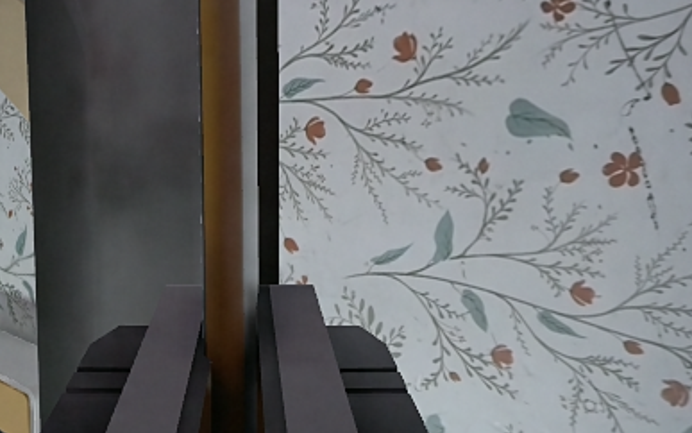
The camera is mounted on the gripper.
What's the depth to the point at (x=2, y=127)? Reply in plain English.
Estimated at 63.2 cm.
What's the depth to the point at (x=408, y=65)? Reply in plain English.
Estimated at 39.1 cm.
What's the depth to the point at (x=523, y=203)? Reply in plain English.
Estimated at 36.4 cm.
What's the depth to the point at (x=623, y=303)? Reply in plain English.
Estimated at 34.3 cm.
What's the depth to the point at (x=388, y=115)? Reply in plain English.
Estimated at 40.0 cm.
